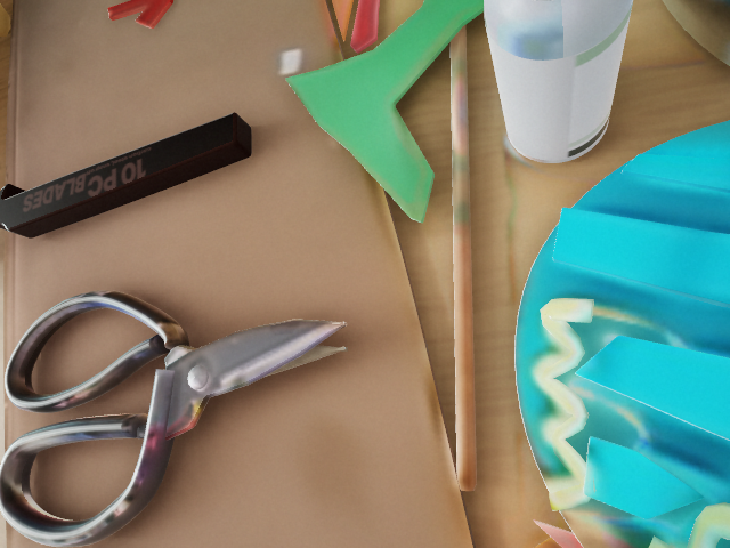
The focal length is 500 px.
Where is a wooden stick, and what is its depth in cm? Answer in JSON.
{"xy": [461, 241], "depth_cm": 16.5}
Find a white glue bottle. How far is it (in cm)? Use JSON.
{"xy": [554, 58], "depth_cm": 11.4}
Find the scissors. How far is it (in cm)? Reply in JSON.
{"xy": [188, 372], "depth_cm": 17.5}
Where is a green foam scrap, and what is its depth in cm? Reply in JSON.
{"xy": [379, 75], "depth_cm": 19.0}
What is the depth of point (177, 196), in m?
0.211
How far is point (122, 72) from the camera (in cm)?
24.4
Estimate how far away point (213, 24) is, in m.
0.231
